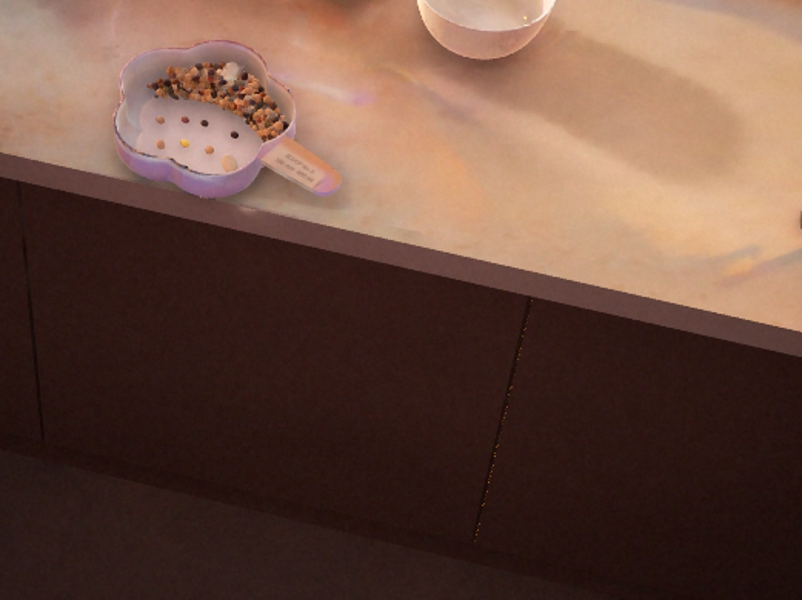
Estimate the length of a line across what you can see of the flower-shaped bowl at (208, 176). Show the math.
True span ~ 14.7 cm
Edge pixels: (112, 121), (296, 116)
Span in the image = sqrt((296 - 112)**2 + (121 - 116)**2) = 184 px
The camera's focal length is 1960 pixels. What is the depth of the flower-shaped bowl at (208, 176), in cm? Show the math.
Depth = focal length * true span / span in the image = 1960 * 14.7 / 184 = 156.6 cm
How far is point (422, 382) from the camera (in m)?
1.92
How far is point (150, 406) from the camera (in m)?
2.07
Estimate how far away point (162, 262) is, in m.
1.87
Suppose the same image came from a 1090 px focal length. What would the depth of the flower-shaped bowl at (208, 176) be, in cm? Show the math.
Depth = focal length * true span / span in the image = 1090 * 14.7 / 184 = 87.1 cm
